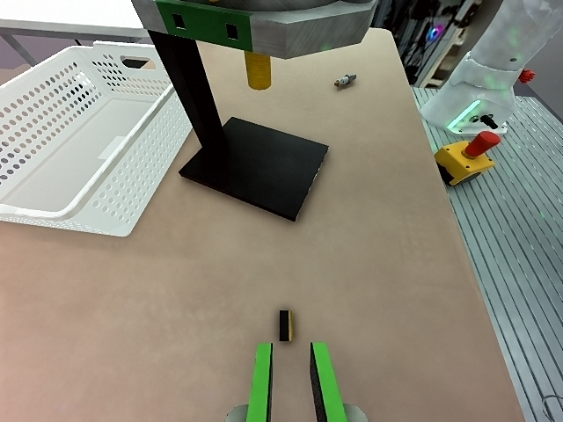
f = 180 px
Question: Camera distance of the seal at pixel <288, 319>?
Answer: 6.5in

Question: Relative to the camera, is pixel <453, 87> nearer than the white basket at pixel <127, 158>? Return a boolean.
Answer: False

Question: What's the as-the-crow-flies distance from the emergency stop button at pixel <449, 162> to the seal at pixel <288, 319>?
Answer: 18.8in

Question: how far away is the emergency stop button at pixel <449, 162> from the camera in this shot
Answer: 15.3in

